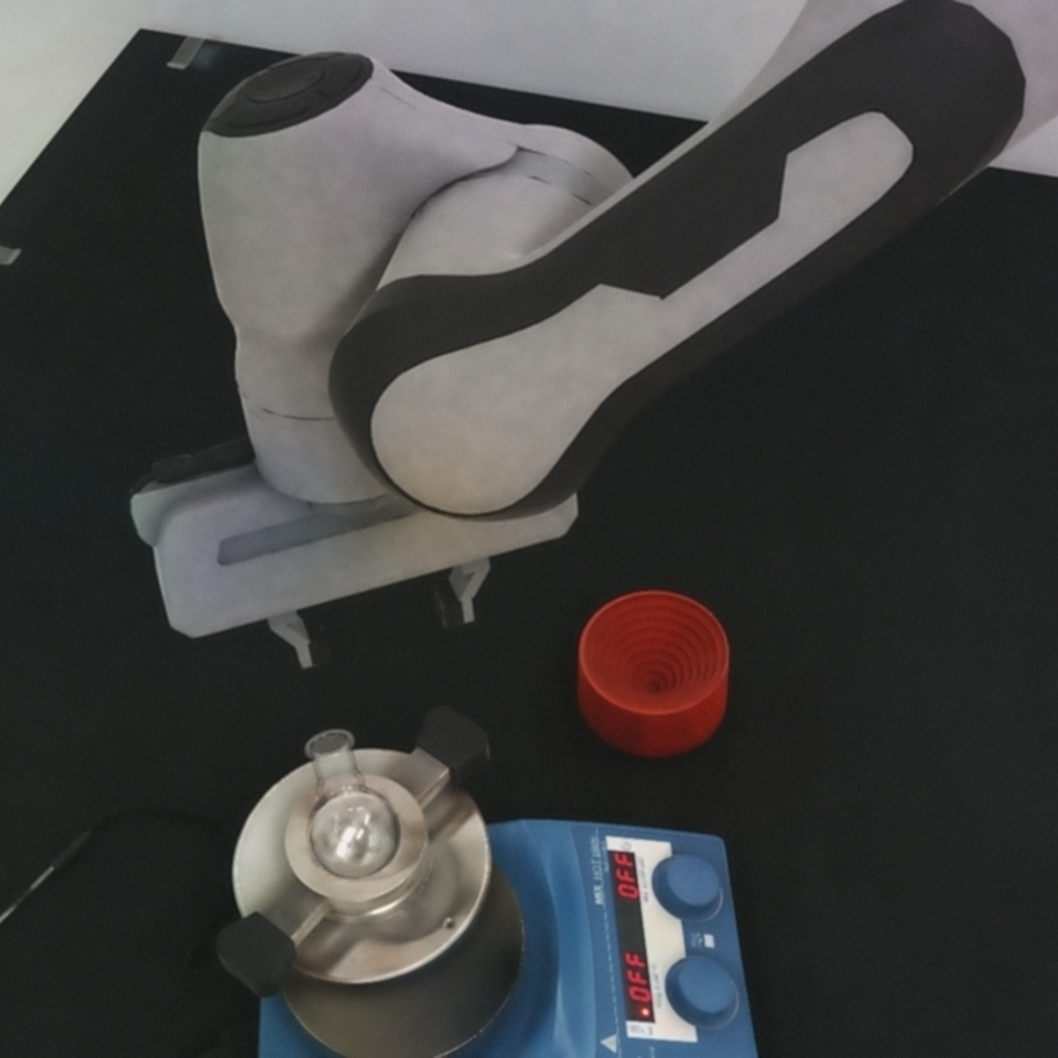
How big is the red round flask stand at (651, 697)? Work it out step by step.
Physical span: about 10.7 cm
Edges: (649, 756), (656, 592)
Span in pixels = sqrt((656 - 649)^2 + (756 - 592)^2) = 164 px
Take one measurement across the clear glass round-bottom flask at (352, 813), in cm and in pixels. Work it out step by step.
Physical span: about 7.8 cm
Edges: (350, 732), (354, 878)
Span in pixels = sqrt((354 - 350)^2 + (878 - 732)^2) = 146 px
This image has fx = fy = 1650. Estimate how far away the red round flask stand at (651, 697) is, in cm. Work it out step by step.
Distance = focal length * physical span / span in pixels = 1650 * 10.7 / 164 = 107.7 cm
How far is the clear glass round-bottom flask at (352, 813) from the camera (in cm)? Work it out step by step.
Distance = focal length * physical span / span in pixels = 1650 * 7.8 / 146 = 88.2 cm
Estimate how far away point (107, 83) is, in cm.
155.9
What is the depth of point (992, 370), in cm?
123.0
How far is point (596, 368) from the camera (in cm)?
54.9
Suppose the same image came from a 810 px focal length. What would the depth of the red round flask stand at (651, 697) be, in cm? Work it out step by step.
Distance = focal length * physical span / span in pixels = 810 * 10.7 / 164 = 52.8 cm
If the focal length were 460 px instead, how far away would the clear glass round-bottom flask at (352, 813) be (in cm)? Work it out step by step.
Distance = focal length * physical span / span in pixels = 460 * 7.8 / 146 = 24.6 cm
